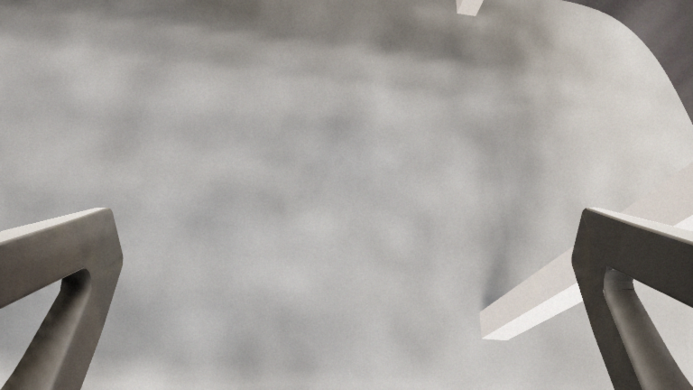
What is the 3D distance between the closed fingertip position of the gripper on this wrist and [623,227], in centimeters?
5.4

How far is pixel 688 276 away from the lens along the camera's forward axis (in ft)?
0.267

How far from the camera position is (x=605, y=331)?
105 mm

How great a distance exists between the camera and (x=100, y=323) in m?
0.110

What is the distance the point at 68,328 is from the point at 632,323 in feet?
0.343

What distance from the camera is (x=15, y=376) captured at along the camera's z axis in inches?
3.73

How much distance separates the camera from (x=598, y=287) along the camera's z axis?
0.354ft

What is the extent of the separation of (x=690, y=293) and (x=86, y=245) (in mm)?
103

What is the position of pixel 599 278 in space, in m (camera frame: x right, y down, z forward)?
(0.050, 0.016, 0.108)

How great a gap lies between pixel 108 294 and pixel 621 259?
0.331ft

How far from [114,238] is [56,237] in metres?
0.023

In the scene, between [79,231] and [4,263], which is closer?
[4,263]

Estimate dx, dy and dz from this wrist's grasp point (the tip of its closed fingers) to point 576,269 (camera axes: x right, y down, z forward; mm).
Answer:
(50, 8, 0)

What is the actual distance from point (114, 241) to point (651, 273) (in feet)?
0.339

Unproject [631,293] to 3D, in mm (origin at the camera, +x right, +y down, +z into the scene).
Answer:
(55, 19, 105)

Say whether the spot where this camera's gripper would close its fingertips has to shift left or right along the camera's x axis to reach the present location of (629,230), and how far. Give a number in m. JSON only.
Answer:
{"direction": "right", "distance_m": 0.050}

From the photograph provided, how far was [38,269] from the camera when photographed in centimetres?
8.9

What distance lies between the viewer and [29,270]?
0.284 feet

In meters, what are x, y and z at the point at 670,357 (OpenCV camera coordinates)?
(0.058, 0.029, 0.097)

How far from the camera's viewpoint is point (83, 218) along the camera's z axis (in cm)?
10.3

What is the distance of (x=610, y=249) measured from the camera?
0.338ft
